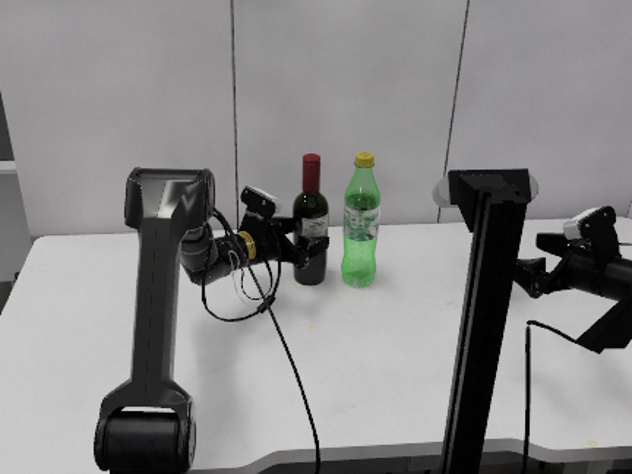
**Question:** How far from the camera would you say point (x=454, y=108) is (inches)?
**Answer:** 53.5 in

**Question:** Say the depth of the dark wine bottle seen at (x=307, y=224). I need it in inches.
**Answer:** 48.0 in

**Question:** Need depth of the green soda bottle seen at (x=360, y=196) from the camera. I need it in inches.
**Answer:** 47.0 in

